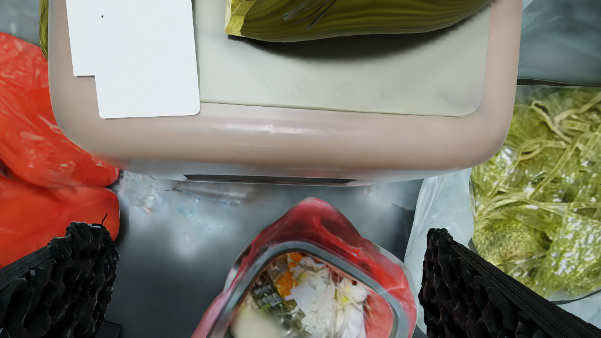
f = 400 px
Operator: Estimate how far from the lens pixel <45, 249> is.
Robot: The depth is 7.8 cm.
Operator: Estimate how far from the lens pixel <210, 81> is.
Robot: The depth is 21.7 cm.
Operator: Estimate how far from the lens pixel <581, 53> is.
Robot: The depth is 60.7 cm.
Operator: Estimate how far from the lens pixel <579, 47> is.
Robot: The depth is 60.1 cm.
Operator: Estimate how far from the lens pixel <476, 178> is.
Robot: The depth is 64.0 cm.
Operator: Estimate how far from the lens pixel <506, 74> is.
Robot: The depth is 24.0 cm.
